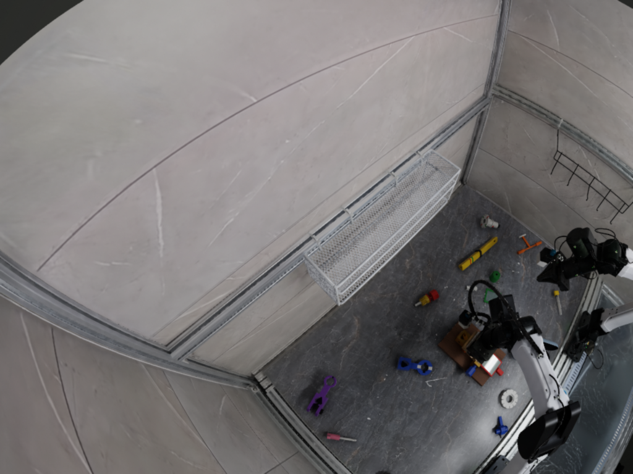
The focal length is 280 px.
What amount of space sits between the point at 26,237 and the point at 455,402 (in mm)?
1005

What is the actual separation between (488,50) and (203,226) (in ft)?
3.016

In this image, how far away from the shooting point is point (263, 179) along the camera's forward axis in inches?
15.60

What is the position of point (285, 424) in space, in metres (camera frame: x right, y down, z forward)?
(-0.099, 0.594, 0.756)

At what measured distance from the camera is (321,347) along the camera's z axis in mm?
842

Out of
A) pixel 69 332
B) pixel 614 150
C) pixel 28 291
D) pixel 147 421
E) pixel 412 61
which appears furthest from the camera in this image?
pixel 614 150

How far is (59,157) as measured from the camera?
0.183 m

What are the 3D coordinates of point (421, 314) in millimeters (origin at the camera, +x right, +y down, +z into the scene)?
(340, 252, 851)

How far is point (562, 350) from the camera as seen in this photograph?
67.0 centimetres

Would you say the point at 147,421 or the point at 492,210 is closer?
the point at 147,421

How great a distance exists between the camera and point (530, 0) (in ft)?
1.443

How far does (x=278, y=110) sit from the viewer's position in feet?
1.100

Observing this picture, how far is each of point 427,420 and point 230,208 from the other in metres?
0.782

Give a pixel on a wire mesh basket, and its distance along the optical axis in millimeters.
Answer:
[321, 275], 534 millimeters

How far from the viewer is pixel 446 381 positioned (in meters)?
0.718

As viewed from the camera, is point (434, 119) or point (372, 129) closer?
point (372, 129)

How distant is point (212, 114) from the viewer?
0.279 m

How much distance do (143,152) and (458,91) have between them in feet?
2.543
